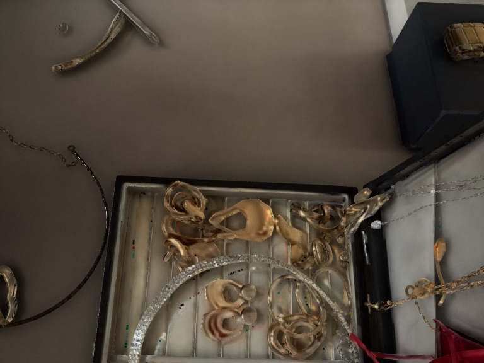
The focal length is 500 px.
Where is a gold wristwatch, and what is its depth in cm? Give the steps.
Position in the image: (462, 34)
Edge pixels: (463, 23), (463, 59)
Size in pixels = 59 - 23 = 36 px
Real size: about 2.3 cm
Depth = focal length * real size / size in pixels = 500 * 2.3 / 36 = 31.9 cm
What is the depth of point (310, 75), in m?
0.387
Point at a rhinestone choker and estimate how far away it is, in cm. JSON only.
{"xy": [136, 337], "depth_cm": 27.7}
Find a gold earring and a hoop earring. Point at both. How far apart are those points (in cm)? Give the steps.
Gold earring: at (213, 291), depth: about 29.3 cm
Hoop earring: at (321, 303), depth: about 29.3 cm
Difference in the image plane: about 6.3 cm
Depth difference = 29.3 - 29.3 = 0.0 cm
Straight-line distance = sqrt(difference in the image plane^2 + depth difference^2) = sqrt(6.3^2 + 0.0^2) = 6.3 cm
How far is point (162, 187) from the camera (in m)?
0.310
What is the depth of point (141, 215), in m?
0.310
